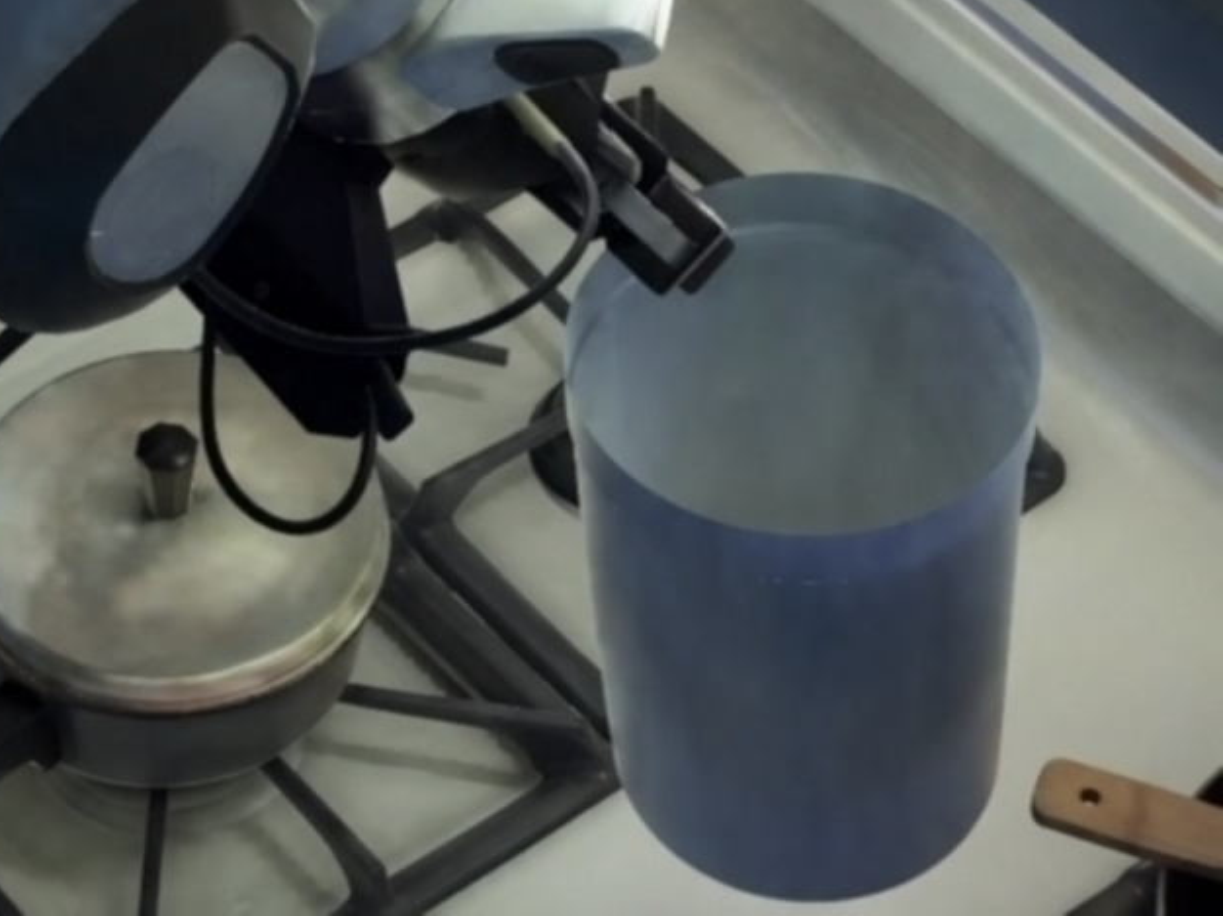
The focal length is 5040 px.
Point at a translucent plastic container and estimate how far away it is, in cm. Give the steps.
Location: (768, 409)
Edge pixels: (801, 172), (801, 902)
Size in pixels = 902 - 172 = 730 px
True size: about 23.0 cm
Depth = focal length * true size / size in pixels = 5040 * 23.0 / 730 = 158.8 cm
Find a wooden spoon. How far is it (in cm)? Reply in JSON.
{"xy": [1067, 790], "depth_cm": 169.4}
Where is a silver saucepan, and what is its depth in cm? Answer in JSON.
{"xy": [28, 709], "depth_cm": 176.4}
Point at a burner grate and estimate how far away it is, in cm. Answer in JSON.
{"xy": [465, 651], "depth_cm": 187.3}
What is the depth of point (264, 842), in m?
1.834
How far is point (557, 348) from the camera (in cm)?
200.4
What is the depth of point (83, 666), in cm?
174.4
